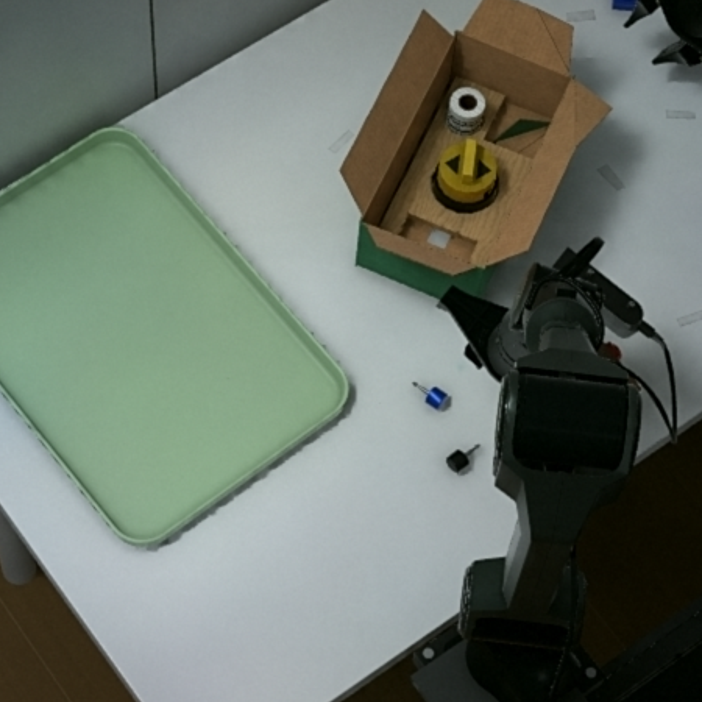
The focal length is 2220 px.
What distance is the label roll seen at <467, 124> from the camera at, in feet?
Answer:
Estimated at 7.1 feet.
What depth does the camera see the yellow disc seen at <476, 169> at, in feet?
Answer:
Its depth is about 7.0 feet.
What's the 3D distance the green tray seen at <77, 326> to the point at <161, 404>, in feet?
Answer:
roughly 0.4 feet
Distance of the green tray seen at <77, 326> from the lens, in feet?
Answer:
Maybe 6.8 feet.
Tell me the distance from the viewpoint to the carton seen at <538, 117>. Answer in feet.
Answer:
Estimated at 7.2 feet.
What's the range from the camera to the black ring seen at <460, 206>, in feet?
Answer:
Around 7.0 feet.
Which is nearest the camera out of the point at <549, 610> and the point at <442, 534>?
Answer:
That would be the point at <549, 610>.
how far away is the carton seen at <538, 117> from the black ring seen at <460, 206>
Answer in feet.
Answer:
0.5 feet or so.
